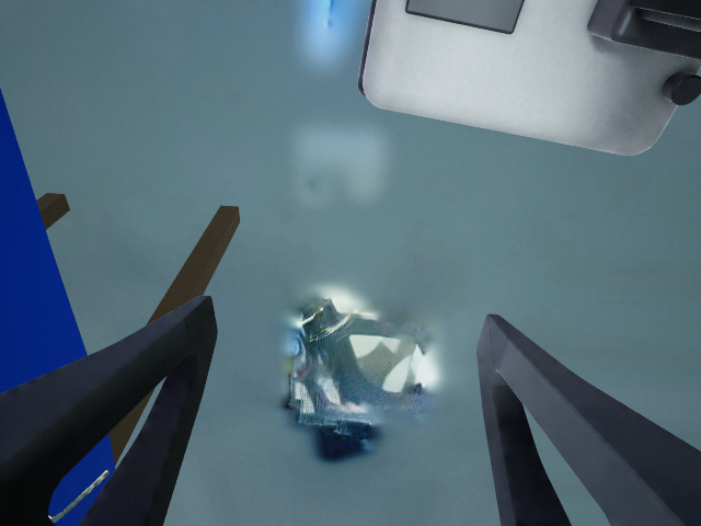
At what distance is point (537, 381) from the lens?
0.082 m

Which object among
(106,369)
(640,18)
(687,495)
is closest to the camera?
(687,495)

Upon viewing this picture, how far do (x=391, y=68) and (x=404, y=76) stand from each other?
0.86 inches

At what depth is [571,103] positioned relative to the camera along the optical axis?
63.7 cm

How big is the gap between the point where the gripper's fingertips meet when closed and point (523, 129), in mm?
653

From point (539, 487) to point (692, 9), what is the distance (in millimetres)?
489

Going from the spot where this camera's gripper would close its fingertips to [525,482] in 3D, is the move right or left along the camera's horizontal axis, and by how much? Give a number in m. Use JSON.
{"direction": "right", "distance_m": 0.038}

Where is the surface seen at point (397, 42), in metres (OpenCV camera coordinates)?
(0.064, -0.306, 0.602)

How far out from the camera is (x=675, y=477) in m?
0.055

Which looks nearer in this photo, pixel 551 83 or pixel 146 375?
pixel 146 375

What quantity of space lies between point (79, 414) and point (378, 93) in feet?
2.130

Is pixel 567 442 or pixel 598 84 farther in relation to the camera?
pixel 598 84

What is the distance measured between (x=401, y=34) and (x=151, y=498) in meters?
0.632

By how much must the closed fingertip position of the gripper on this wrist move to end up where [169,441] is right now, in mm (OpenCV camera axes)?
(-39, 23, -21)

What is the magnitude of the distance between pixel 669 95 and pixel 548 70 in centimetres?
16.9

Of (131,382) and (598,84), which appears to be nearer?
(131,382)

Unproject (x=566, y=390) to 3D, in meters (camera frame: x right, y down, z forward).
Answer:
(0.037, 0.022, 0.075)

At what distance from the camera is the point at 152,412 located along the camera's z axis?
0.099 metres

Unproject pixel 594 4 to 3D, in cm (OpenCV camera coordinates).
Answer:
(31.7, -33.5, 56.6)

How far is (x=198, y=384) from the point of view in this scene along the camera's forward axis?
108 millimetres

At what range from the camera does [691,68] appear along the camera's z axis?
60.5 centimetres

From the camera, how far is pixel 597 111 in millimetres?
642

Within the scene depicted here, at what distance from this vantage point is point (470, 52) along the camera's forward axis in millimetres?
605

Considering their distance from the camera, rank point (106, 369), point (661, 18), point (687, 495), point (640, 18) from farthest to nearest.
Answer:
1. point (640, 18)
2. point (661, 18)
3. point (106, 369)
4. point (687, 495)

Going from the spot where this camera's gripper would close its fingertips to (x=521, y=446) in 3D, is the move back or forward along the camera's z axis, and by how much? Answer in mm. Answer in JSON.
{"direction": "back", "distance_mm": 20}

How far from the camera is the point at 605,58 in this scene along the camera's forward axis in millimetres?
601

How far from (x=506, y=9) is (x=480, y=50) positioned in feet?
0.185
